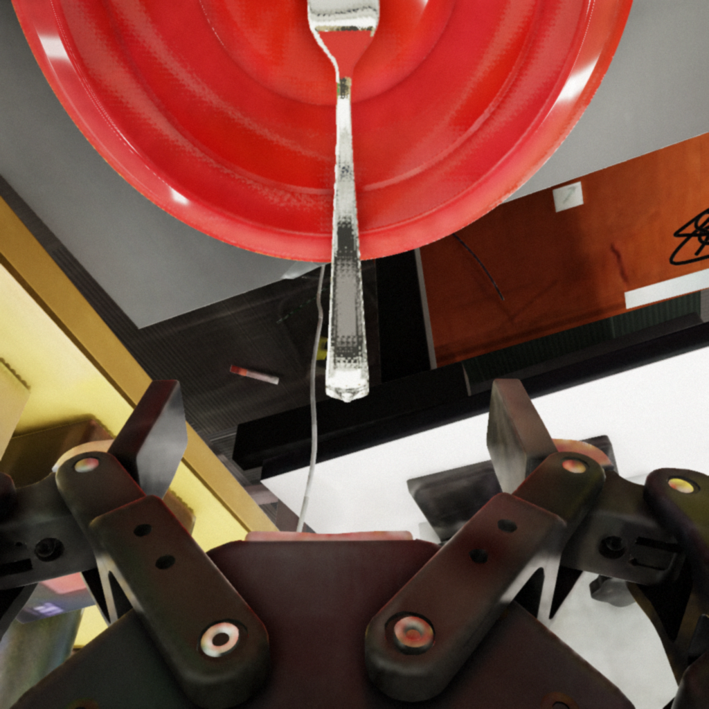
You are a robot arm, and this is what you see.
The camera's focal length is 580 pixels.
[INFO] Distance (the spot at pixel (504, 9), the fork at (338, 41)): 6 cm
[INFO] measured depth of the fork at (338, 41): 20 cm
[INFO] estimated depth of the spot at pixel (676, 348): 46 cm
